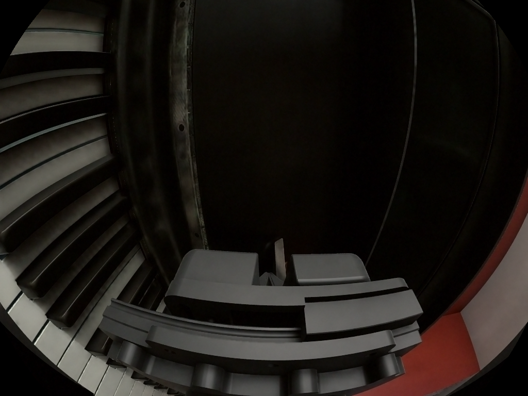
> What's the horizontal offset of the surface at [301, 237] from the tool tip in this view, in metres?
right: 0.032 m
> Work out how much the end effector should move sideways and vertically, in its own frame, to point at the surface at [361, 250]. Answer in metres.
right: 0.114 m, then down: 0.032 m
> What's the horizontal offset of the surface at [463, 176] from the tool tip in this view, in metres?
right: 0.321 m
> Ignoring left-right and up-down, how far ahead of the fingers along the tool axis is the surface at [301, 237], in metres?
0.042 m
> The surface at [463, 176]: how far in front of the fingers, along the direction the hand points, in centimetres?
10.9 cm
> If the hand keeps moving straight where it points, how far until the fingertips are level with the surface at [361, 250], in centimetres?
6.1 cm
